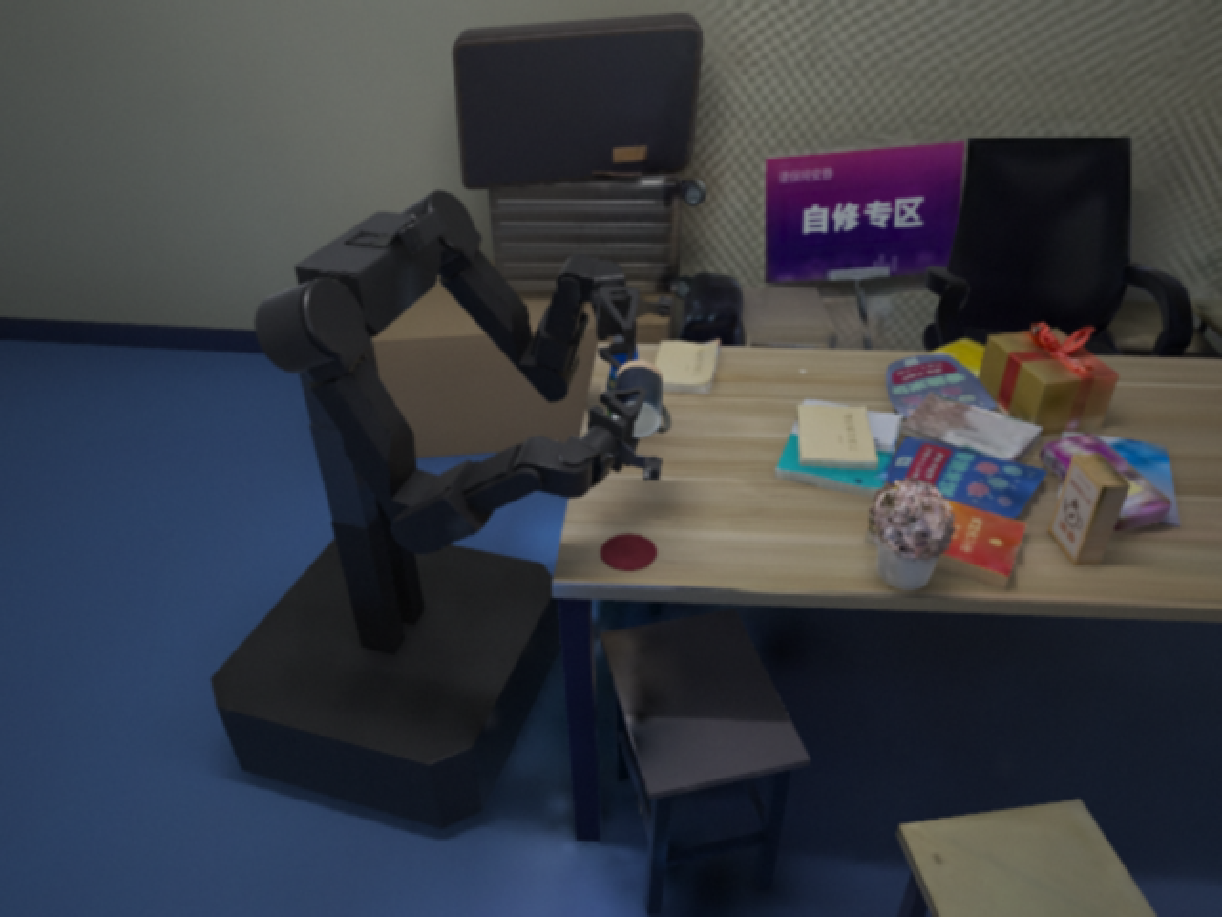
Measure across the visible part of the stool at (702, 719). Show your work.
True size ≈ 43.2 cm
Opposite edges: (680, 619), (731, 851)
Size in the image = √((731 - 680)² + (851 - 619)²) = 238 px
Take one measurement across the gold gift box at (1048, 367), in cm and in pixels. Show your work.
True size ≈ 23.1 cm
Opposite edges: (1048, 324), (1048, 435)
Size in the image = 435 - 324 = 111 px
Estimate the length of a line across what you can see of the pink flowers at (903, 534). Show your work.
True size ≈ 11.8 cm
Opposite edges: (872, 540), (952, 525)
Size in the image = √((952 - 872)² + (540 - 525)²) = 81 px
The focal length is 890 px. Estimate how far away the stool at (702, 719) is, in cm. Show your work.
Depth = focal length × true size / size in the image = 890 × 43.2 / 238 = 161.5 cm
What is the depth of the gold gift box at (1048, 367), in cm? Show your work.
Depth = focal length × true size / size in the image = 890 × 23.1 / 111 = 185.2 cm
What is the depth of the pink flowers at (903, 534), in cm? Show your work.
Depth = focal length × true size / size in the image = 890 × 11.8 / 81 = 129.7 cm
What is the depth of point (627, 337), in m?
1.577
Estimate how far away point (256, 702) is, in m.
1.826
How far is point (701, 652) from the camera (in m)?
1.693
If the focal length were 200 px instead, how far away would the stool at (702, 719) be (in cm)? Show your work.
Depth = focal length × true size / size in the image = 200 × 43.2 / 238 = 36.3 cm
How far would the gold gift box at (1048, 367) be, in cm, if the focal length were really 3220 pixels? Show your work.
Depth = focal length × true size / size in the image = 3220 × 23.1 / 111 = 670.1 cm
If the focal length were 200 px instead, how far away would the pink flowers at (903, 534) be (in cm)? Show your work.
Depth = focal length × true size / size in the image = 200 × 11.8 / 81 = 29.1 cm
